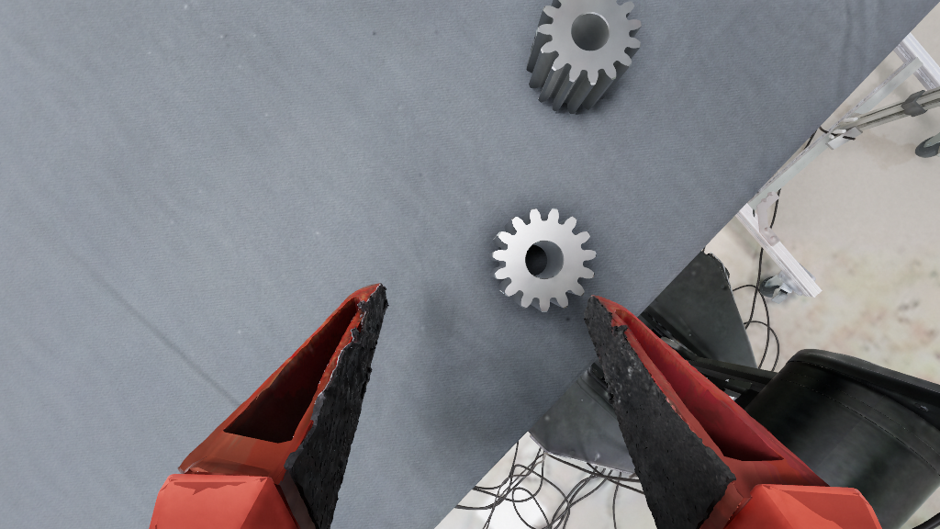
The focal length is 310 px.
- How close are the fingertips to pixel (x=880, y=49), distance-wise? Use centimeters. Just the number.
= 23.3
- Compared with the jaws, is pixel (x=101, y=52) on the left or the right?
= left
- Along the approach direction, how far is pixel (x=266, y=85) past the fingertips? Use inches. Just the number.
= 3.3
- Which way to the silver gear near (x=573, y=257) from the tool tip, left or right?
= right
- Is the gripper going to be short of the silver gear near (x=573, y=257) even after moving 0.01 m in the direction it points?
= yes
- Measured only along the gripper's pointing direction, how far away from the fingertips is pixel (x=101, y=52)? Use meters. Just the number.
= 0.090
